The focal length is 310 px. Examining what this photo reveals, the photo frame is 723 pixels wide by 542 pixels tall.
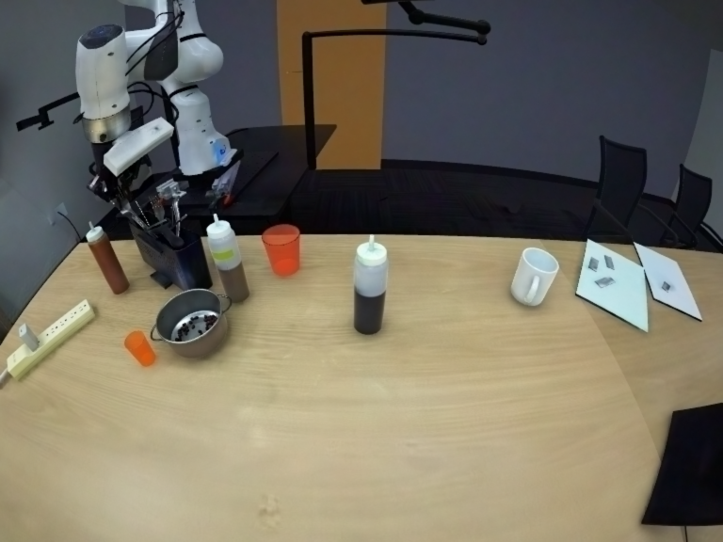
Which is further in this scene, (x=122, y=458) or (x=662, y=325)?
(x=662, y=325)

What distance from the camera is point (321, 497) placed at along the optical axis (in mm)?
301

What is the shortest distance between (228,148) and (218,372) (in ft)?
2.576

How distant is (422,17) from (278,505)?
0.695 m

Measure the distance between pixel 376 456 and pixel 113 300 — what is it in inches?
24.30

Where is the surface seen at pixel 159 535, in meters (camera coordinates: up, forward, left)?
(-0.325, 0.227, 0.248)

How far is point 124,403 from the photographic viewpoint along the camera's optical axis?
1.195 ft

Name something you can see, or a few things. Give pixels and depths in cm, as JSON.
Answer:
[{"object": "sauce bottle", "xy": [225, 258], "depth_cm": 48.1}, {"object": "white board", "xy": [595, 284], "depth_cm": 59.0}, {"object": "metal pot", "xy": [194, 342], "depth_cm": 41.7}]

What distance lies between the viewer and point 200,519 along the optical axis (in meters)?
0.258

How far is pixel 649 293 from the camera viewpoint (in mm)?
573

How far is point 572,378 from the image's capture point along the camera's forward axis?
0.417m

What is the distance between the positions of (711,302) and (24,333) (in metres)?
1.768

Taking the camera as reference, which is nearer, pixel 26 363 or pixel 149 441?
pixel 149 441

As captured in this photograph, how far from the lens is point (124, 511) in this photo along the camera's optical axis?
237mm

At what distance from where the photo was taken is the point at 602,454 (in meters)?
0.308

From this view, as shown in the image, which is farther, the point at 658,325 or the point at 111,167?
the point at 658,325

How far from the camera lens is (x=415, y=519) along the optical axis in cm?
27.9

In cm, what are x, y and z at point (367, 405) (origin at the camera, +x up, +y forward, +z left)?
(-18.4, 40.3, -0.8)
